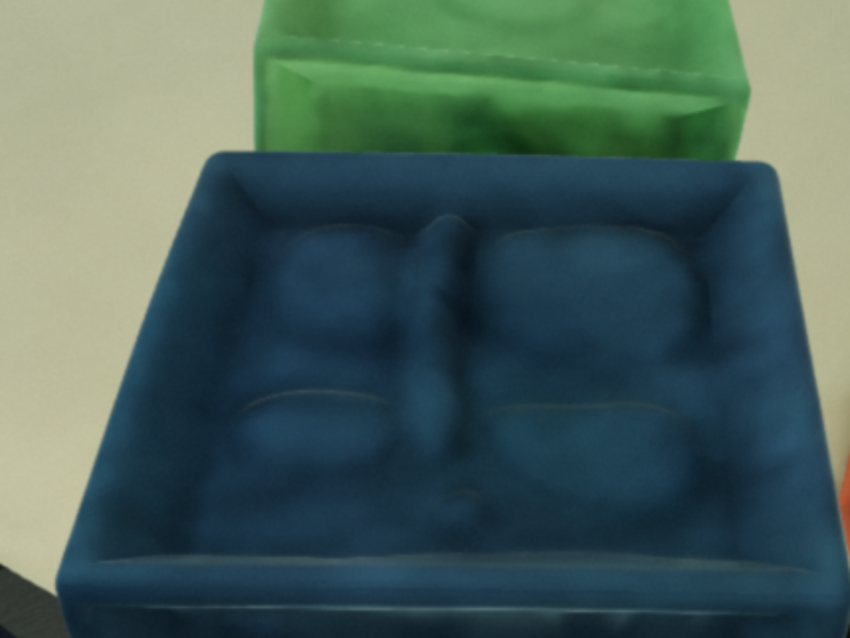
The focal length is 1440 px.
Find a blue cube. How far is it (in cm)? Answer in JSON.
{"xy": [444, 452], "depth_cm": 11.1}
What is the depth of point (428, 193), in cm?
13.5
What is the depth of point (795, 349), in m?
0.115
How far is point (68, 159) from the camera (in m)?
0.421
